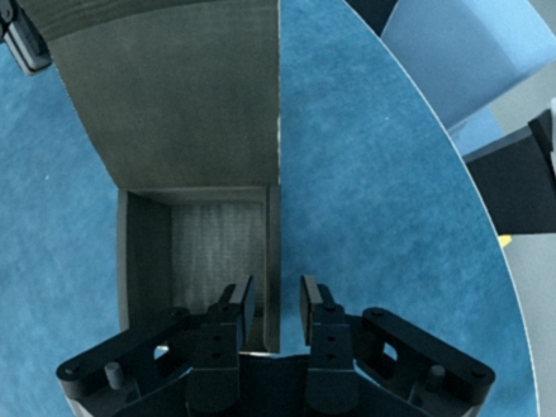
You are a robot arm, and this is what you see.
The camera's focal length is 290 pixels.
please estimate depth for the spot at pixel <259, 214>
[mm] 252 millimetres
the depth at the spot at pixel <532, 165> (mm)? 284 millimetres
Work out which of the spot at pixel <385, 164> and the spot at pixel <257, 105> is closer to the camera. the spot at pixel <257, 105>
